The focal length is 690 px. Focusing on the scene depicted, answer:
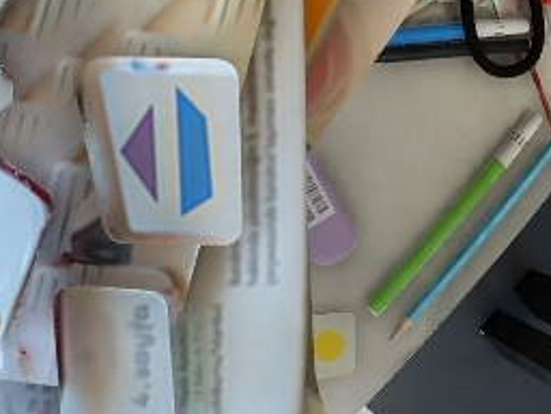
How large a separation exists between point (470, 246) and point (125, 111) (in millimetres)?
300

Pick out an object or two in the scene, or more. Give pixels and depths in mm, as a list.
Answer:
- white card [102, 348]: 133 mm
- light blue pencil [530, 173]: 394 mm

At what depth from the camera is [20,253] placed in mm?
128

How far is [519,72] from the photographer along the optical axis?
37.7 cm

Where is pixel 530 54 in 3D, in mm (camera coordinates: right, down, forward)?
(150, -90, 378)

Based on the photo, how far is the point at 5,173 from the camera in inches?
4.94

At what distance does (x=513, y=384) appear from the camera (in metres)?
1.19

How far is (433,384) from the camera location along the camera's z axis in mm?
1144

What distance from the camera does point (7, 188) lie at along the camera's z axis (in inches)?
4.96

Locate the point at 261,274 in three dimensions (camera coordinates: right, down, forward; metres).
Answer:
(-0.003, 0.014, 0.144)

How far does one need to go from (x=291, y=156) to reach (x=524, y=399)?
121.0cm

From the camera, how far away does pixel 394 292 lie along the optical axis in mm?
379

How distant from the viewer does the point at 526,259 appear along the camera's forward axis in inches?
45.63
